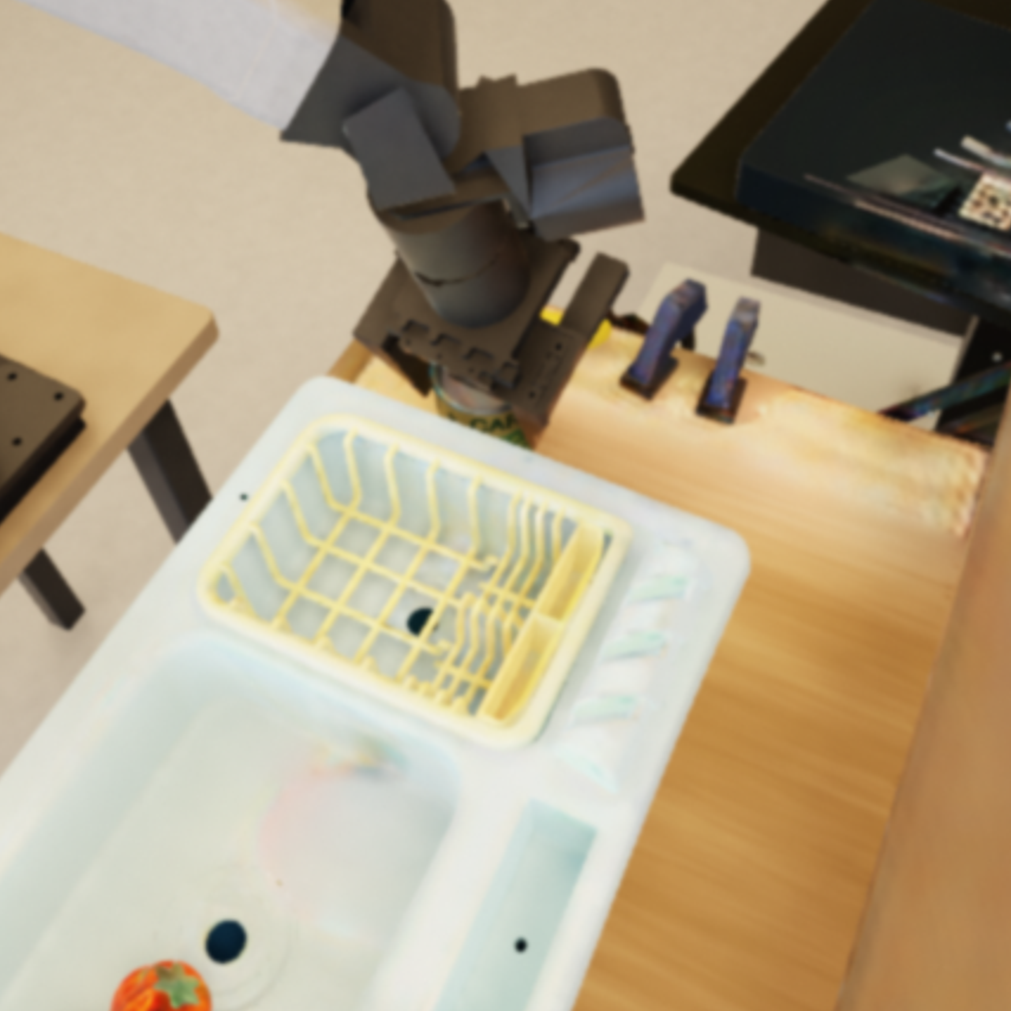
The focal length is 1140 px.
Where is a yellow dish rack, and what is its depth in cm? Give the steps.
Pixel: (571, 588)
Edges: (253, 495), (582, 647)
Span in pixels = √((582 − 253)² + (647 − 495)²) = 362 px
Physical span ≈ 18.3 cm
Depth = focal length × physical span ÷ span in pixels = 1140 × 18.3 ÷ 362 = 57.6 cm
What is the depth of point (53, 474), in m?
0.729
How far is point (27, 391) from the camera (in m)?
0.740
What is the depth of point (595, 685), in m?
0.493
